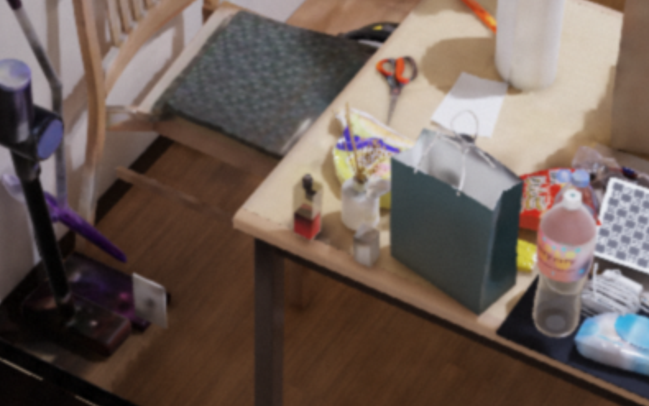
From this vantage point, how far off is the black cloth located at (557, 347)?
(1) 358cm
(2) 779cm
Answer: (1)
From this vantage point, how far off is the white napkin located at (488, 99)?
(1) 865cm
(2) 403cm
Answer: (2)
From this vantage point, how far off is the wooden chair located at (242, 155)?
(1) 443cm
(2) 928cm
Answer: (1)
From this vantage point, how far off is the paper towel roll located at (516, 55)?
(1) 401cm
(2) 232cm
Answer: (1)
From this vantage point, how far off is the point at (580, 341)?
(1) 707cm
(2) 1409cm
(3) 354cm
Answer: (3)
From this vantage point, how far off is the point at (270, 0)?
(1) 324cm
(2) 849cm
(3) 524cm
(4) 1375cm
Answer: (3)
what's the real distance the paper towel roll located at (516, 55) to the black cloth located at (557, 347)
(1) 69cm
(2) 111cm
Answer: (1)
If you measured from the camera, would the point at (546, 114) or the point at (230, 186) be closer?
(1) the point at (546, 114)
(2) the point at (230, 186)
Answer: (1)
